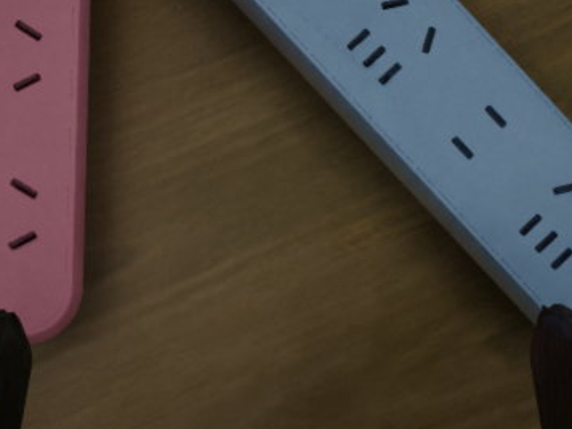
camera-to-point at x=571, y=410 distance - 13 cm
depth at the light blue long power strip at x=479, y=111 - 28 cm
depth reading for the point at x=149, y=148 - 31 cm
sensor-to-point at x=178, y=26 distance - 31 cm
